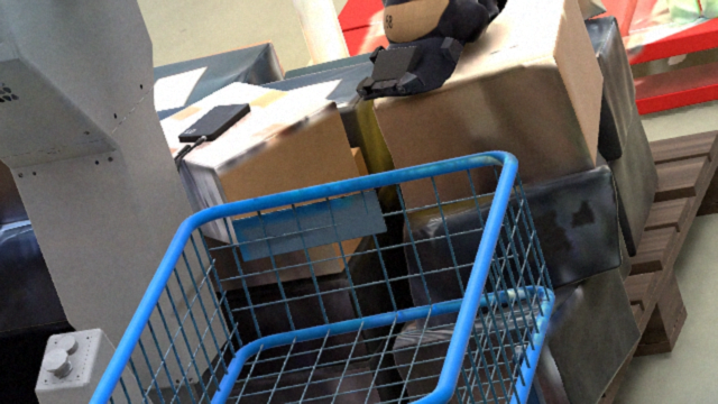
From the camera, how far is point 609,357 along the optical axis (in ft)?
15.07

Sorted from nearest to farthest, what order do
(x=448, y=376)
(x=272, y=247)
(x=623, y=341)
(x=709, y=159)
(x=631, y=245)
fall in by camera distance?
(x=448, y=376)
(x=272, y=247)
(x=623, y=341)
(x=631, y=245)
(x=709, y=159)

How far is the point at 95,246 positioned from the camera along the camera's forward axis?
416.1 centimetres

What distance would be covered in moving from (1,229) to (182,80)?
2.658 ft

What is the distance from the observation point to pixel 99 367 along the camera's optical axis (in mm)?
4026

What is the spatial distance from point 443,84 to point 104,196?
626mm

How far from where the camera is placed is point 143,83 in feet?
13.71

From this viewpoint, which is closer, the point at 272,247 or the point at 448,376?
the point at 448,376

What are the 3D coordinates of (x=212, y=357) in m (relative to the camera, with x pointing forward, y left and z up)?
(4.275, 0.221, -0.235)

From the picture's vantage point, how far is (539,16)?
4.61m

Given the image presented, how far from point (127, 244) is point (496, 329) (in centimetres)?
82.2

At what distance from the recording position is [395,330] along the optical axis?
461.0 cm

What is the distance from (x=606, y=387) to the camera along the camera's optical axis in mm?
4581

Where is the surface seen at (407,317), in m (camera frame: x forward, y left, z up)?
(3.917, -0.068, -0.159)

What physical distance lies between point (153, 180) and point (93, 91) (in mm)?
194

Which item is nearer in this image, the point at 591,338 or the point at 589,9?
the point at 591,338

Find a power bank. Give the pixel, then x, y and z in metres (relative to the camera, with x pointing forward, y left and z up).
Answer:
(220,125), at (4.389, 0.215, 0.119)

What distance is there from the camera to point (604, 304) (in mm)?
4593

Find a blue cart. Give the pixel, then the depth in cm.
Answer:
(296, 228), 389.8 cm
